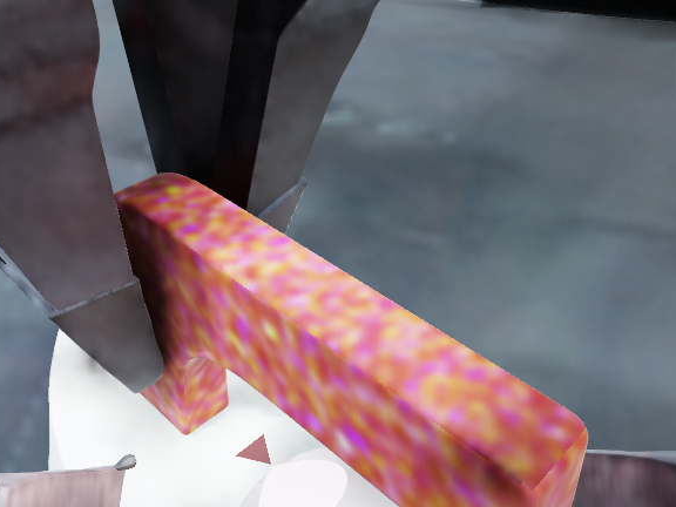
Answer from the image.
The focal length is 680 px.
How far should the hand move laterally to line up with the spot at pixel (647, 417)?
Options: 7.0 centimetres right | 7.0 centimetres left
7.0 centimetres right
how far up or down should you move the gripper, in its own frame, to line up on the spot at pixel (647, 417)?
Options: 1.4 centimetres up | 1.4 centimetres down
1.4 centimetres down
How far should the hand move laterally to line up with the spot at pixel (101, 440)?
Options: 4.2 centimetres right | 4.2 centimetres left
4.2 centimetres left
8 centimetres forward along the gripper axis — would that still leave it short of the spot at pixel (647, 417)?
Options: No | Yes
No
